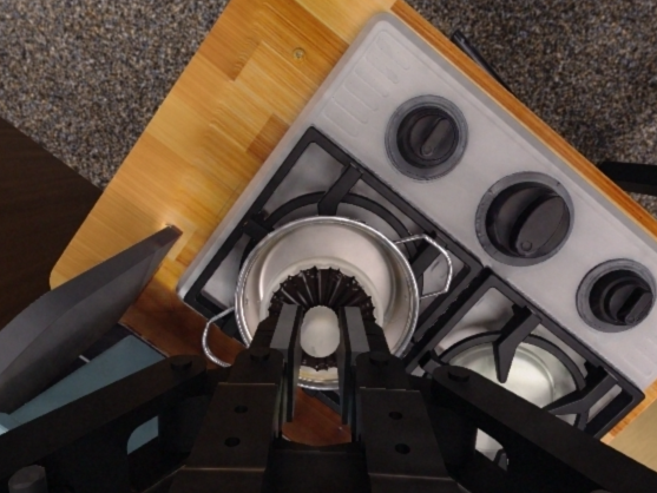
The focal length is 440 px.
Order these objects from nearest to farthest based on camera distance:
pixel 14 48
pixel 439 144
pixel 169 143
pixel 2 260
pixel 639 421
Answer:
pixel 439 144 → pixel 169 143 → pixel 639 421 → pixel 2 260 → pixel 14 48

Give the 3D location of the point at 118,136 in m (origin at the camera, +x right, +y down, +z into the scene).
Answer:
(-0.379, -0.199, 0.788)

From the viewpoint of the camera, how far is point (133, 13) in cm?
74.0

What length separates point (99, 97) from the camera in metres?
0.772

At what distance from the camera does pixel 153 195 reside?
283 millimetres

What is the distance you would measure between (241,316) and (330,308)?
9.2 cm

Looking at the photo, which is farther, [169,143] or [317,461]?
[169,143]

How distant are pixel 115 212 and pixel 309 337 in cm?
20.2

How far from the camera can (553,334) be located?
0.926 ft

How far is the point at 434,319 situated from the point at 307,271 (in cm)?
14.6

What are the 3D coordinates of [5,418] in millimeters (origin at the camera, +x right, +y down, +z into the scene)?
(-106, 56, 144)

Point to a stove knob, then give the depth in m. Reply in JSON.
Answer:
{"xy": [421, 135], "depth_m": 0.248}

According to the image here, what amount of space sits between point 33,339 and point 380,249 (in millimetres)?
172

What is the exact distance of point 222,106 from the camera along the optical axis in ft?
0.886

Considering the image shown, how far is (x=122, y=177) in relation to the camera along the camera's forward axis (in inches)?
11.04

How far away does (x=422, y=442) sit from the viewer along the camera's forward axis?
0.074m

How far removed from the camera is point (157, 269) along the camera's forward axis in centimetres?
29.5
